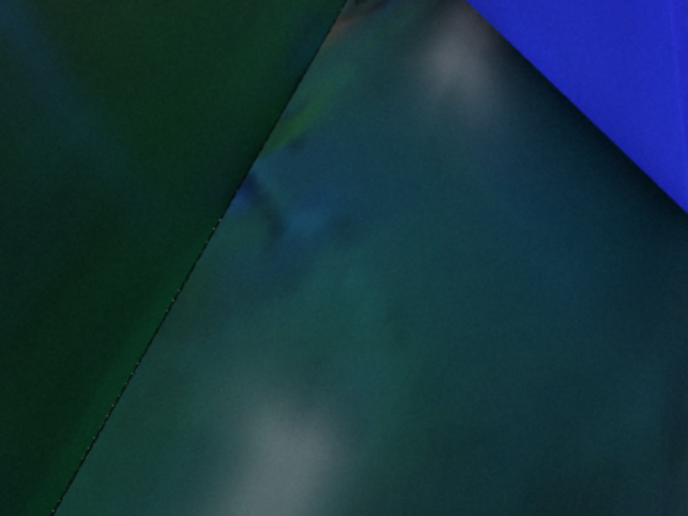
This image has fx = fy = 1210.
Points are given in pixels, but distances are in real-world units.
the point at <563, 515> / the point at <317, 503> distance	3.4 cm.
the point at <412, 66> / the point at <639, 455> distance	11.2 cm.
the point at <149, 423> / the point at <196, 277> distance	3.3 cm.
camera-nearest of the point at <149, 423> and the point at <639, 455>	The point at <639, 455>.
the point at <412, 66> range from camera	24.7 cm.
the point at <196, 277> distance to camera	21.3 cm.
